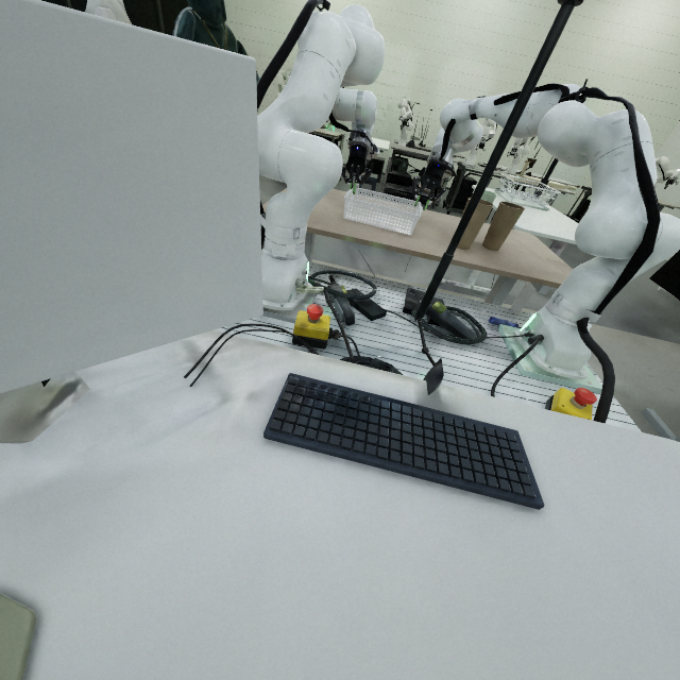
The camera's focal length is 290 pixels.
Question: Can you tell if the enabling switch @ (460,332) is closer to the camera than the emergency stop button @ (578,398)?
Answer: nope

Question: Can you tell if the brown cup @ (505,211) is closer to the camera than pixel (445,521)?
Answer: nope

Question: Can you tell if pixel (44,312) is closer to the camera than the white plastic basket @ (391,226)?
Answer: yep

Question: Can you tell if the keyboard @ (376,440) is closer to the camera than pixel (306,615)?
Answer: nope

